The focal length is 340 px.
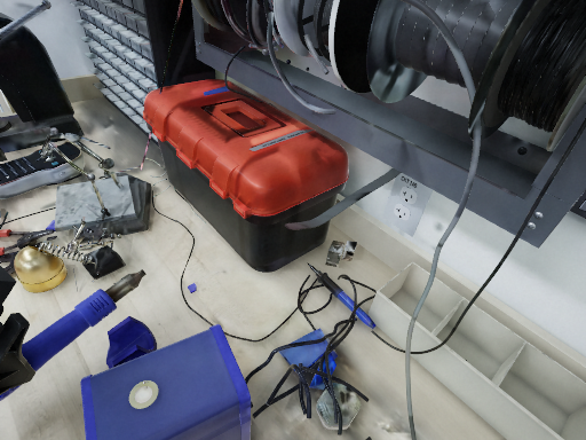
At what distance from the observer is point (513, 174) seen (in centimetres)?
44.5

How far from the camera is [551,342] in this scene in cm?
51.0

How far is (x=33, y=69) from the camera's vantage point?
0.835 metres

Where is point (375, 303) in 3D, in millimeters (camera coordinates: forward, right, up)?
(564, 137, -137)

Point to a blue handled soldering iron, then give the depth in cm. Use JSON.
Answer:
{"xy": [324, 277], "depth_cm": 63.2}

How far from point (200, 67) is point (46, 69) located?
385 millimetres

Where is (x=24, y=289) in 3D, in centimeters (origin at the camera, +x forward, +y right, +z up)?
(58.0, -45.7, -11.8)

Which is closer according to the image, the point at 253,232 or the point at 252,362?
the point at 252,362

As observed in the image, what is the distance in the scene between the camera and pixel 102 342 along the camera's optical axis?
523 millimetres

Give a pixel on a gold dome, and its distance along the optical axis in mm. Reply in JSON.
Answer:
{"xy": [41, 287], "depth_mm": 571}

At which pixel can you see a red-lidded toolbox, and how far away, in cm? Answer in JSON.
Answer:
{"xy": [226, 178], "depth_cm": 53.7}

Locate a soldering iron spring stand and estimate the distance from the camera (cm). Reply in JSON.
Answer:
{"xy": [97, 269], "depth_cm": 60.5}

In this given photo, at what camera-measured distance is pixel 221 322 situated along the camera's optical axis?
1.857 feet

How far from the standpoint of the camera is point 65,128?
3.086ft

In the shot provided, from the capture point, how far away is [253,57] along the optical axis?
28.50 inches

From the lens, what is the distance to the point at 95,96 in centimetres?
117.3

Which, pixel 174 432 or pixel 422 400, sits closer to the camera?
pixel 174 432

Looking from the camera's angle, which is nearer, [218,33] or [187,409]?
[187,409]

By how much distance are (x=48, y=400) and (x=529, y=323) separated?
704 millimetres

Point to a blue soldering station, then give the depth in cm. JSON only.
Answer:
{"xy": [211, 402], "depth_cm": 34.0}

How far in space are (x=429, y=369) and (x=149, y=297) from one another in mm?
476

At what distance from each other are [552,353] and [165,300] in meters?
0.617
